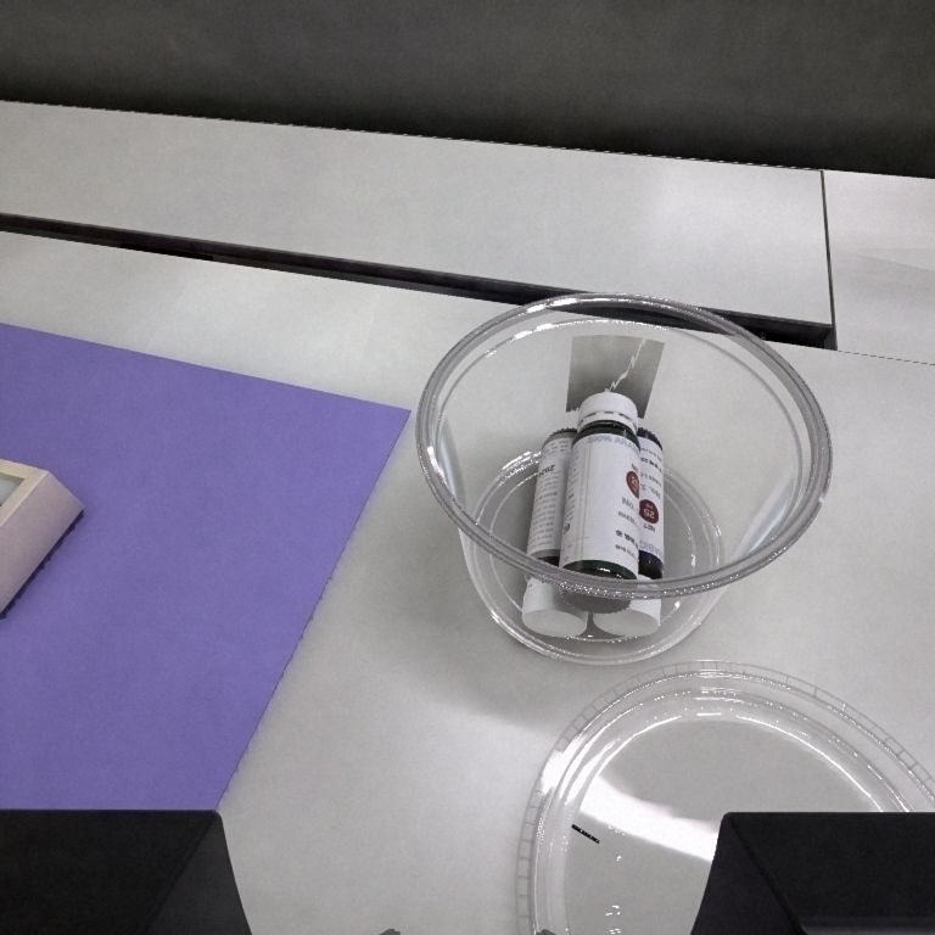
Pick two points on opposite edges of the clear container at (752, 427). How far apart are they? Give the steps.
Real size: about 12.1 cm
Opposite edges: (470, 581), (750, 332)
Apparent size = sqrt((750 - 470)^2 + (581 - 332)^2) = 375 px
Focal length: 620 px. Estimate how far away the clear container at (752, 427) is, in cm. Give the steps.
Depth = focal length * real size / apparent size = 620 * 12.1 / 375 = 20.0 cm
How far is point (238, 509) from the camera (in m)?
0.255
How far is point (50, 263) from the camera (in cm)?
37.8
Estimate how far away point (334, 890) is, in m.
0.176
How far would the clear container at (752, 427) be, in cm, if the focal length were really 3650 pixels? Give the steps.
Depth = focal length * real size / apparent size = 3650 * 12.1 / 375 = 117.8 cm
